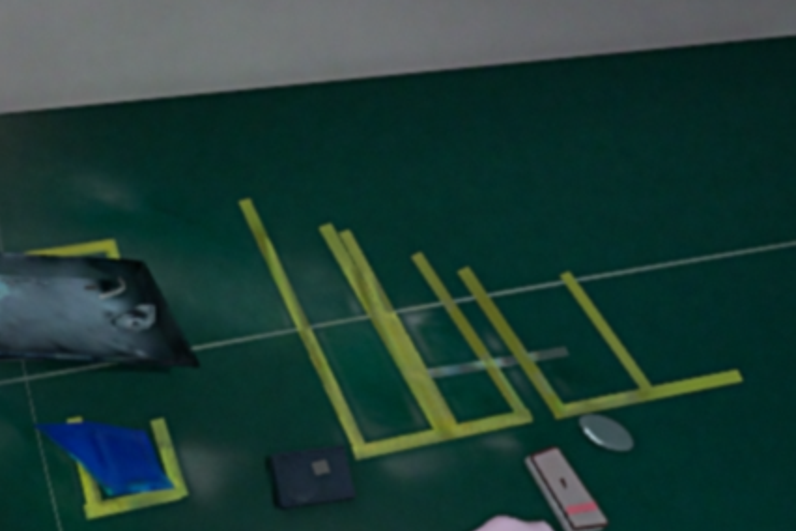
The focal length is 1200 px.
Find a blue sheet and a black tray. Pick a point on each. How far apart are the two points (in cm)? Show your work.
Blue sheet: at (129, 460), depth ≈ 221.1 cm
Black tray: at (55, 330), depth ≈ 224.5 cm
Gap across the image ≈ 27.8 cm
Depth gap = 224.5 - 221.1 = 3.4 cm
Distance = √(gap across the image² + depth gap²) = √(27.8² + 3.4²) = 28.0 cm
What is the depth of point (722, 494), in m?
2.44
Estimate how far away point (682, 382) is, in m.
2.55
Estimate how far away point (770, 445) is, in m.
2.52
